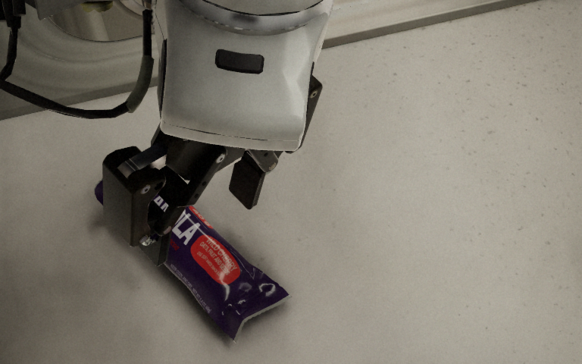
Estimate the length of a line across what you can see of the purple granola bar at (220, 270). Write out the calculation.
True size ≈ 4.0 cm
Opposite edges: (195, 298), (238, 252)
Size in the image = √((238 − 195)² + (298 − 252)²) = 63 px
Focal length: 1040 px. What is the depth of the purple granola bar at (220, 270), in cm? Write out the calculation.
Depth = focal length × true size / size in the image = 1040 × 4.0 / 63 = 66.0 cm
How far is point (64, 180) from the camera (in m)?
0.707
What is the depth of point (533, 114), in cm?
75.6
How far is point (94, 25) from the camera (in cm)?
95.0
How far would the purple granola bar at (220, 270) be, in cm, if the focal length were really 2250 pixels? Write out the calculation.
Depth = focal length × true size / size in the image = 2250 × 4.0 / 63 = 142.9 cm
